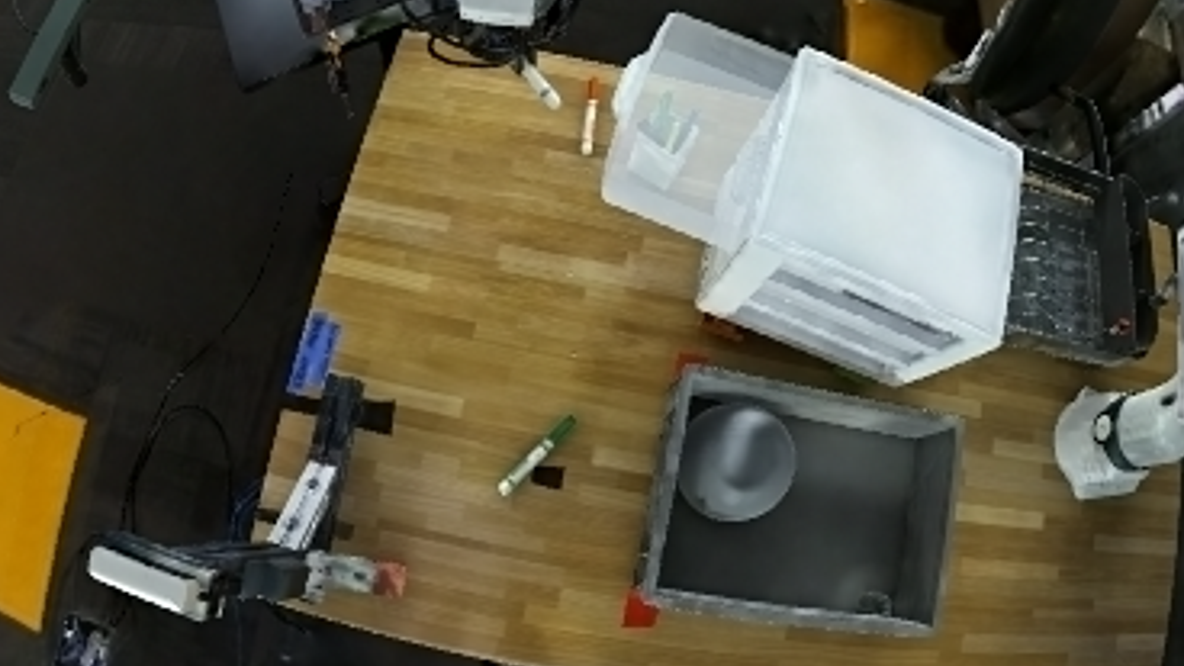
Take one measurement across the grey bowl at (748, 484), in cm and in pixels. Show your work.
True size ≈ 14.9 cm
Edges: (735, 402), (735, 520)
Size in the image = 520 - 402 = 118 px
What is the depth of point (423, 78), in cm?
111.4
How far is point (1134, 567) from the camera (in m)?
0.893
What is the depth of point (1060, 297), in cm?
100.4
